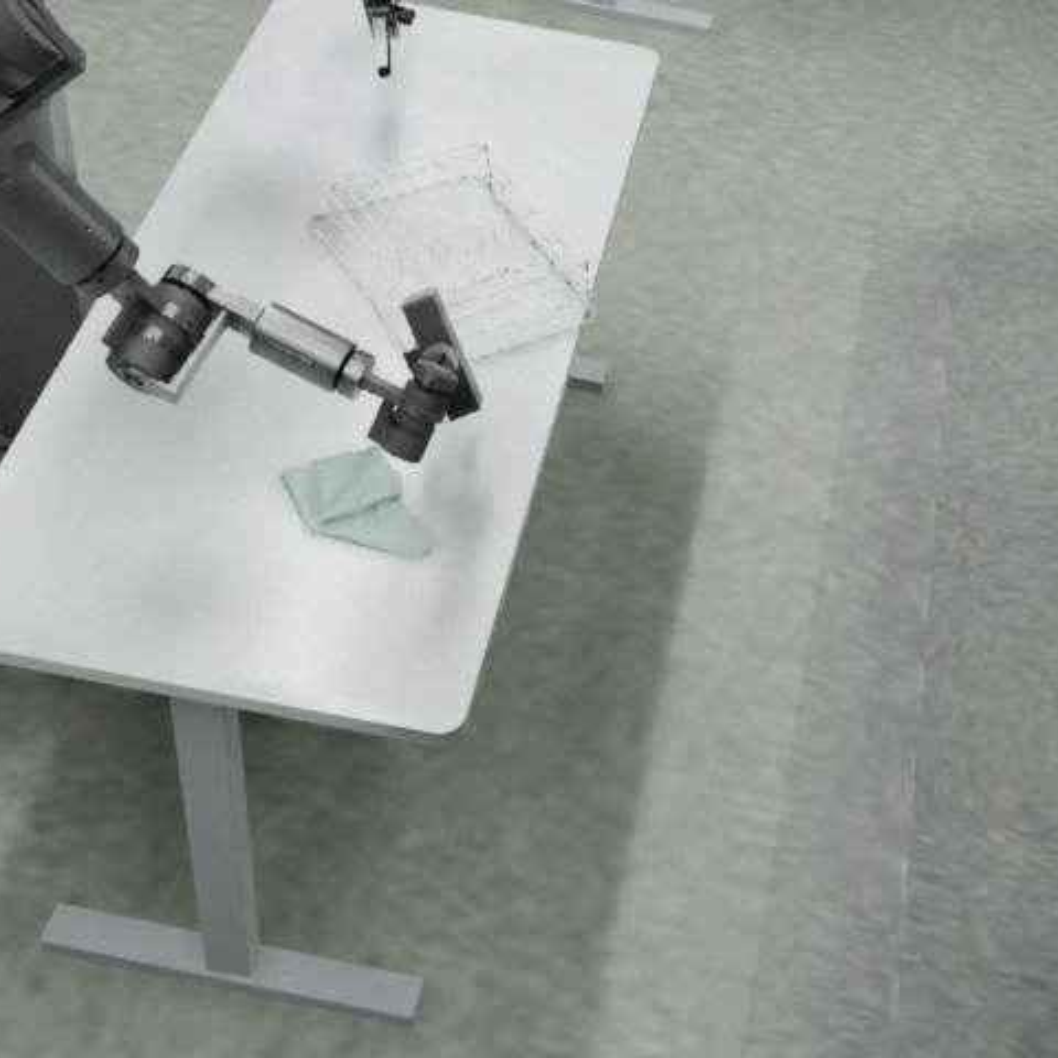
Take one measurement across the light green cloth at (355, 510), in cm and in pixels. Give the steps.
Actual span: about 13.9 cm
Edge pixels: (319, 533), (403, 481)
Span in pixels = sqrt((403 - 319)^2 + (533 - 481)^2) = 99 px
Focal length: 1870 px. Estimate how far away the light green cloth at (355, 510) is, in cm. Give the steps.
Distance = focal length * actual span / span in pixels = 1870 * 13.9 / 99 = 262.6 cm
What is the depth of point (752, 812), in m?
3.194
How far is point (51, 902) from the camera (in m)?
2.913
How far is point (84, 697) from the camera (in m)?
3.187
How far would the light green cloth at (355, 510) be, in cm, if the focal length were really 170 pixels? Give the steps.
Distance = focal length * actual span / span in pixels = 170 * 13.9 / 99 = 23.9 cm
